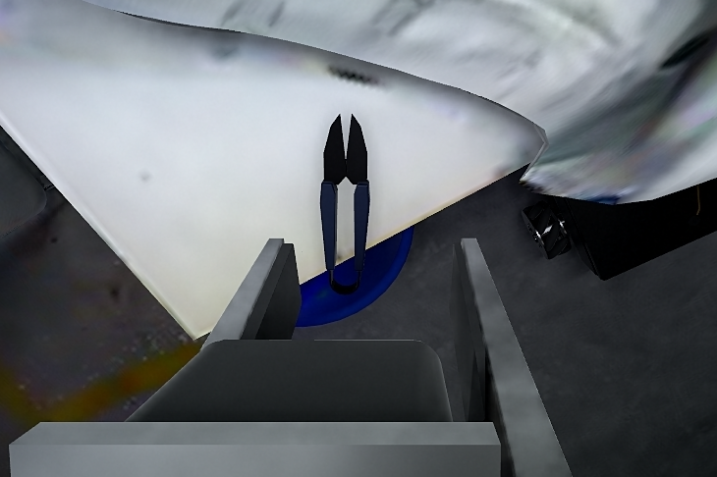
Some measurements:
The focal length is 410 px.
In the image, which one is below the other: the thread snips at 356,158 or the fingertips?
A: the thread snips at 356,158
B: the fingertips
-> B
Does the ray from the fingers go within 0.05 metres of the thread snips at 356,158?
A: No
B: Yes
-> B
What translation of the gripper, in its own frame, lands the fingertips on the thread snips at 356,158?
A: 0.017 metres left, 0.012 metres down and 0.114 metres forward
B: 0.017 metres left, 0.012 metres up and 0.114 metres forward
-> A
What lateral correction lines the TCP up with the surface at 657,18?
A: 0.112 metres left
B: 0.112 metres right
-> B
